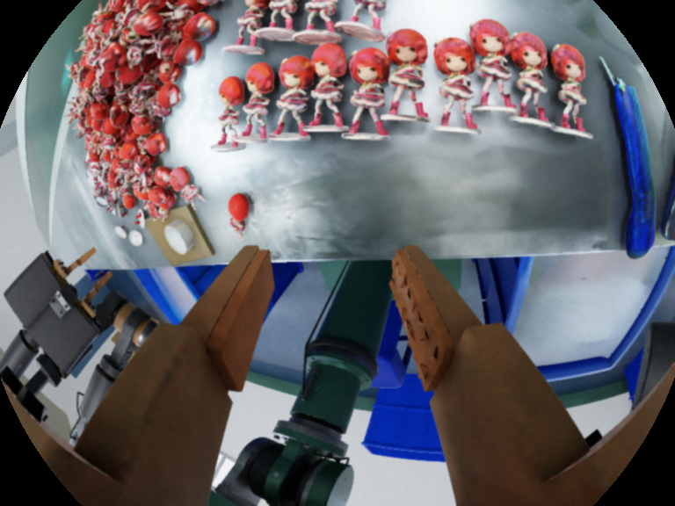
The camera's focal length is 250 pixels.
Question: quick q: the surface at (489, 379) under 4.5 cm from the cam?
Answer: yes

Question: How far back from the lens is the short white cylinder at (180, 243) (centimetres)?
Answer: It's roughly 22 cm from the lens.

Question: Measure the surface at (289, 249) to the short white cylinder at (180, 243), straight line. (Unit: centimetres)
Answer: It comes to 13 cm.

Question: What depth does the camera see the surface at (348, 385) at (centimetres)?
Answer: 37 cm.

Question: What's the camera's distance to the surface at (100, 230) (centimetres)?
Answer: I'd estimate 36 cm.

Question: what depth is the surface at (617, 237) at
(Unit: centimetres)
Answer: It's about 10 cm away.

